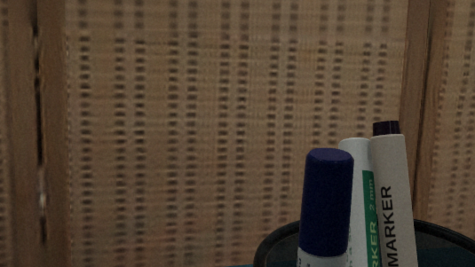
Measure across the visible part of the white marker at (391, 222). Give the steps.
Physical size ≈ 1.4 cm
Opposite edges: (378, 224), (413, 220)
Size in pixels = √((413 − 378)² + (224 − 220)²) = 35 px
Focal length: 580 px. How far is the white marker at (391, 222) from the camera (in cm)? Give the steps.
Distance from the camera = focal length × physical size ÷ size in pixels = 580 × 1.4 ÷ 35 = 23.2 cm
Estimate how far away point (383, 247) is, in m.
0.23
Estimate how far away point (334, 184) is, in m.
0.17
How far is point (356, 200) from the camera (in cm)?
23.0
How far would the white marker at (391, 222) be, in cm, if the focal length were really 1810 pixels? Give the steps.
Distance from the camera = focal length × physical size ÷ size in pixels = 1810 × 1.4 ÷ 35 = 72.4 cm
